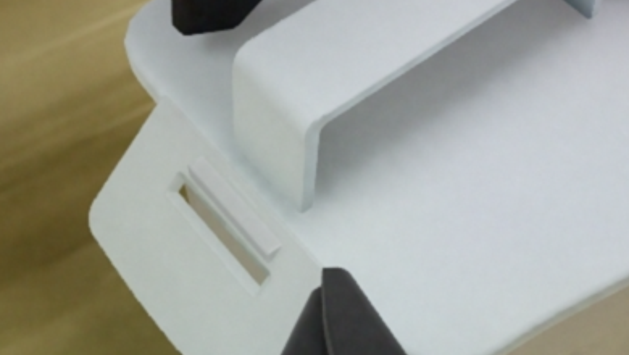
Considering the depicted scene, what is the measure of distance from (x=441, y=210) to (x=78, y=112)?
0.787ft

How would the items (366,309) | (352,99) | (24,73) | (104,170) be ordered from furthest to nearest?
1. (24,73)
2. (104,170)
3. (352,99)
4. (366,309)

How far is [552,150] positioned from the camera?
18.0 centimetres

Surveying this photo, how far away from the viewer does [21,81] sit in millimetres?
393

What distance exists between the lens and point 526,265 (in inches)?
6.60

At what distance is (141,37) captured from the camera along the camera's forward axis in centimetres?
19.7

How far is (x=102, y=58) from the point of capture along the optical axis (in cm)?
40.0

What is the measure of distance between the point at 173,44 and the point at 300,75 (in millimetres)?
44

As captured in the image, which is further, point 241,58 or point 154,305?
point 154,305

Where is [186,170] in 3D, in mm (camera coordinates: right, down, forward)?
(-23, -1, 185)

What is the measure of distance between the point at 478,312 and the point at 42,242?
22.5 cm

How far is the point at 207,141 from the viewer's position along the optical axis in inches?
7.19

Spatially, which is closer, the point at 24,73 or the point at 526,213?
the point at 526,213

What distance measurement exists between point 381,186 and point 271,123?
0.94 inches

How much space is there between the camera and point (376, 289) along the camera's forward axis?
166 millimetres

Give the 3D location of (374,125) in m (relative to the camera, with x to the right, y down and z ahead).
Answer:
(0.011, -0.009, 0.184)

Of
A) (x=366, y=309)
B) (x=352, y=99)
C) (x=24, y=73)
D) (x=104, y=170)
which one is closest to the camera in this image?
(x=366, y=309)

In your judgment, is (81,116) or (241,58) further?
(81,116)

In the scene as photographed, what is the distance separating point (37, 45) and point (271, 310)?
262 millimetres

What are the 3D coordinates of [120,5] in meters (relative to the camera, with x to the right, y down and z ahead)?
(-0.078, -0.069, 0.415)

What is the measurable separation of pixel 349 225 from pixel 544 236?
0.032 meters

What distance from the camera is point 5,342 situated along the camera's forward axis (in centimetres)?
33.2

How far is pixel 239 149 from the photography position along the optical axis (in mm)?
182
